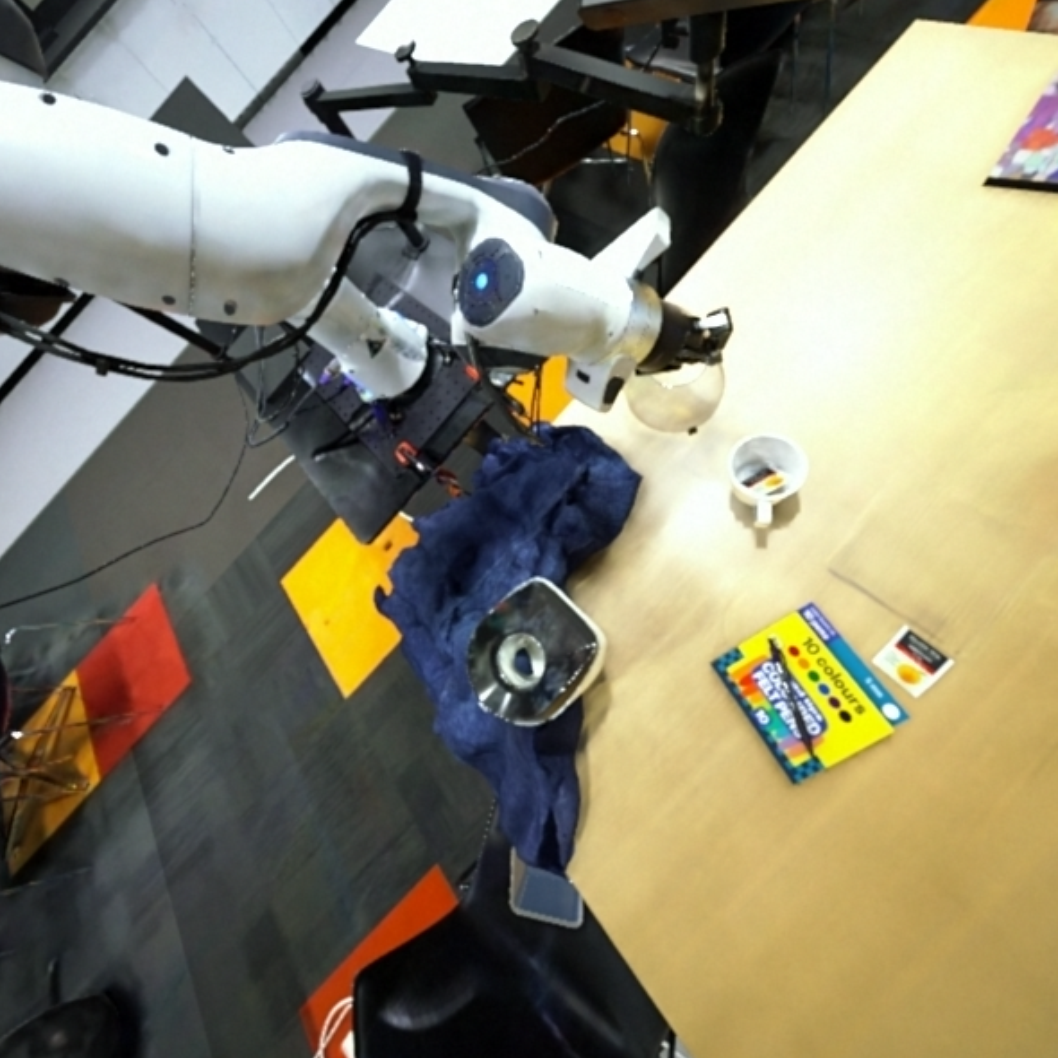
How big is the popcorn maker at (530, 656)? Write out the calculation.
Real size ≈ 16.1 cm
Edge pixels: (481, 706), (578, 609)
Size in pixels = √((578 − 481)² + (706 − 609)²) = 137 px
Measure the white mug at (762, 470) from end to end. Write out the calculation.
Real size ≈ 10.4 cm
Edge pixels: (740, 499), (789, 439)
Size in pixels = √((789 − 740)² + (499 − 439)²) = 77 px
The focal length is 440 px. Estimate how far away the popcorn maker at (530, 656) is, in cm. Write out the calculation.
Distance = focal length × real size ÷ size in pixels = 440 × 16.1 ÷ 137 = 51.7 cm
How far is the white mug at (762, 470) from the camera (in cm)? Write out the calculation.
Distance = focal length × real size ÷ size in pixels = 440 × 10.4 ÷ 77 = 59.4 cm
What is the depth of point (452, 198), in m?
0.380
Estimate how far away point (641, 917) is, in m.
0.575
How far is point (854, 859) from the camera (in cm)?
52.0
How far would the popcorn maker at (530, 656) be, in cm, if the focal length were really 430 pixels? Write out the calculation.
Distance = focal length × real size ÷ size in pixels = 430 × 16.1 ÷ 137 = 50.5 cm
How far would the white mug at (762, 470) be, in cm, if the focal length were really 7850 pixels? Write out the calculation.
Distance = focal length × real size ÷ size in pixels = 7850 × 10.4 ÷ 77 = 1060.3 cm
